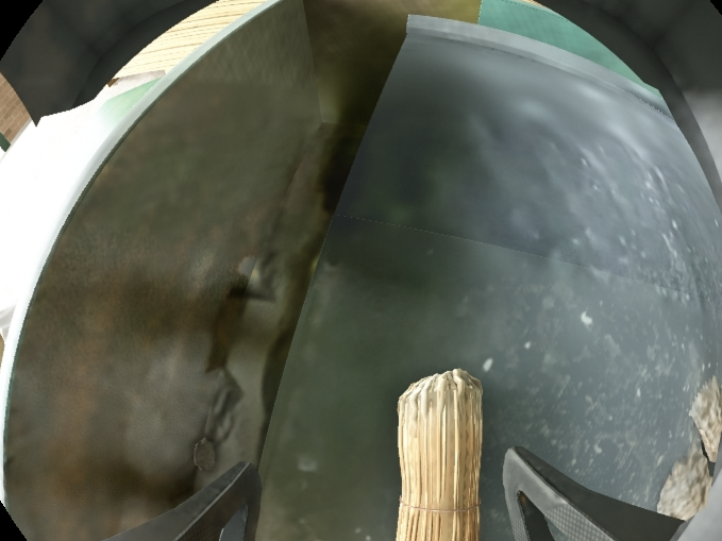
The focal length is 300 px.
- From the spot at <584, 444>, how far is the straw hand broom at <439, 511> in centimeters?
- Around 10.7 cm, point to point.
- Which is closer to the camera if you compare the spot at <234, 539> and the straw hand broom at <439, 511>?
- The spot at <234, 539> is closest.
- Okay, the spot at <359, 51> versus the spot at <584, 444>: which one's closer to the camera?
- It looks like the spot at <584, 444> is nearer.
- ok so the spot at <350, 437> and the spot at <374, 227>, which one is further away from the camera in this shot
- That's the spot at <374, 227>.
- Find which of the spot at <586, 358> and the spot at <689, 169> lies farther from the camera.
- The spot at <689, 169>.
